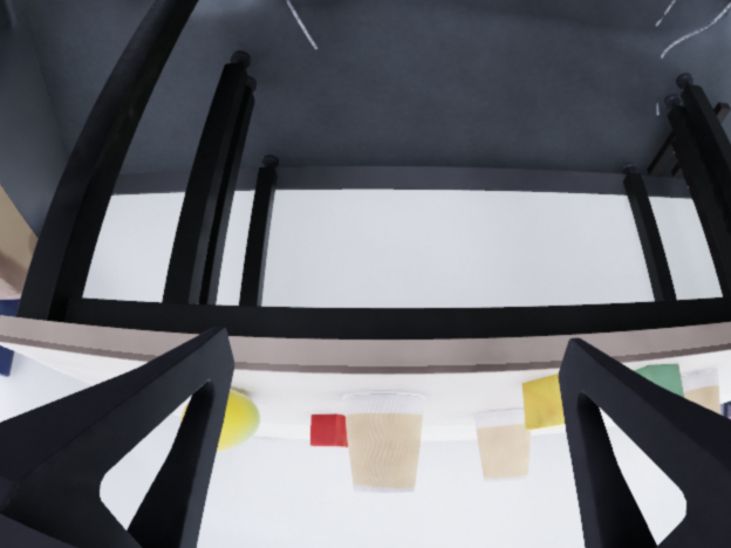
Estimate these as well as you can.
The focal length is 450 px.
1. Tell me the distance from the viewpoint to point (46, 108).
~1033 mm
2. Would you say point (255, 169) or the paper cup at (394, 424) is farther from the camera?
Point (255, 169)
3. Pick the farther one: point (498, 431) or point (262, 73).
Point (262, 73)
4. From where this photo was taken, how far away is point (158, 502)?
~90 mm
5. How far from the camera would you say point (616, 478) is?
~88 mm
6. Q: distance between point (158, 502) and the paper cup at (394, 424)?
~274 mm
